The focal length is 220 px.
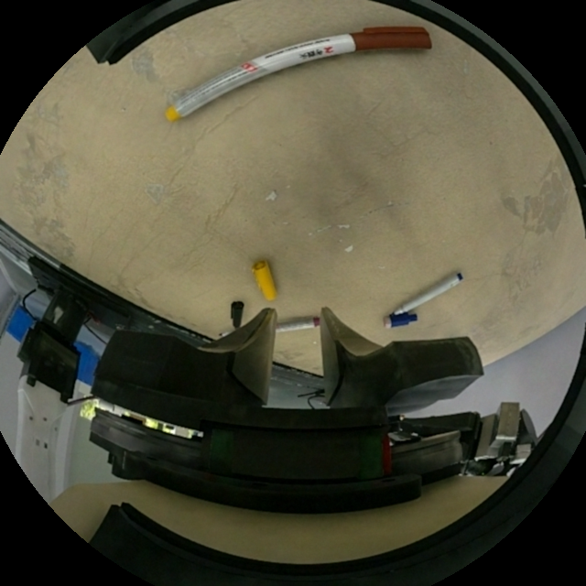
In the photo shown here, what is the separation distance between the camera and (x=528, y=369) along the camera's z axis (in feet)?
1.151

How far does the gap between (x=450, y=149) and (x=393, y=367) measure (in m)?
0.141

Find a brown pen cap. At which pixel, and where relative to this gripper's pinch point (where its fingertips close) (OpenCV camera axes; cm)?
(362, 49), offset (2.9, -11.9, -9.2)

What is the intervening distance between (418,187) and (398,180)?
16 millimetres

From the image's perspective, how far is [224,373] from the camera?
0.212 ft

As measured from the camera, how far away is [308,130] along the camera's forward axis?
0.323 ft

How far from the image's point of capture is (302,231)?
0.155 metres

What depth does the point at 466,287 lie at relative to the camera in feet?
0.634

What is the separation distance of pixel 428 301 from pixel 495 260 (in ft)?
0.297

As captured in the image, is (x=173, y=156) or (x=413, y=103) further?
(x=173, y=156)

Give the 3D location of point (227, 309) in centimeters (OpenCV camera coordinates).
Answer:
(-7.2, 1.8, 23.8)

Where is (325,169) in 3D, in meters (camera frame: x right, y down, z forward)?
(0.019, -0.073, 0.117)

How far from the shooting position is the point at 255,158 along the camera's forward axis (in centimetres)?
11.3

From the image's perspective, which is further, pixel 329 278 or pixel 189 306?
pixel 189 306

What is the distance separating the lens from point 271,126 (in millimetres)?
97

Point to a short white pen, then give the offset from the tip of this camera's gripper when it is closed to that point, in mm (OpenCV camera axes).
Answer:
(417, 298), offset (124, -2, 56)

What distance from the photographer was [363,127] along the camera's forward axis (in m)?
0.094

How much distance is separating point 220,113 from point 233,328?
0.234 m

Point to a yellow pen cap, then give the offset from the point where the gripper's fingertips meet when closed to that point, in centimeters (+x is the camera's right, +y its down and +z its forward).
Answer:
(261, 279), offset (-2.8, -1.8, 3.3)

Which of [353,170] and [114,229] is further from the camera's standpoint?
[114,229]

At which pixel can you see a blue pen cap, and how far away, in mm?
[390,322], 228 mm
